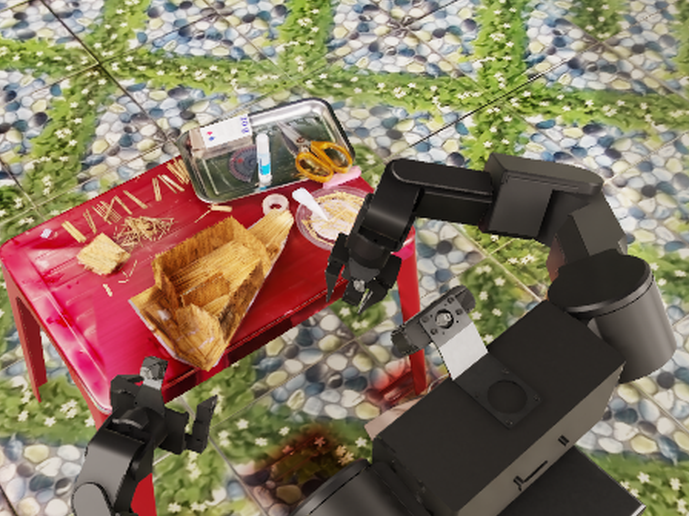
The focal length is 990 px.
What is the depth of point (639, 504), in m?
1.054
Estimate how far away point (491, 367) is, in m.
1.027
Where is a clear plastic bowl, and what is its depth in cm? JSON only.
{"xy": [302, 211], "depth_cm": 178.2}
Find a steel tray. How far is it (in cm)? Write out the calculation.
Position in the image: (325, 122)
Edges: (187, 171), (342, 128)
Apparent size = sqrt((342 - 187)^2 + (171 - 128)^2) = 161 px
Physical size: about 30.9 cm
Distance from the camera = focal length * physical size / apparent size = 990 * 30.9 / 161 = 190.0 cm
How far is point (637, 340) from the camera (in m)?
1.081
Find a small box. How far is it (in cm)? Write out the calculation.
Position in the image: (211, 140)
Edges: (190, 142), (250, 126)
Apparent size = sqrt((250 - 190)^2 + (142 - 126)^2) = 62 px
Physical size: about 11.8 cm
Distance from the camera = focal length * physical size / apparent size = 990 * 11.8 / 62 = 188.4 cm
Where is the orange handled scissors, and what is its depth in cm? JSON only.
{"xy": [322, 146], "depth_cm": 187.0}
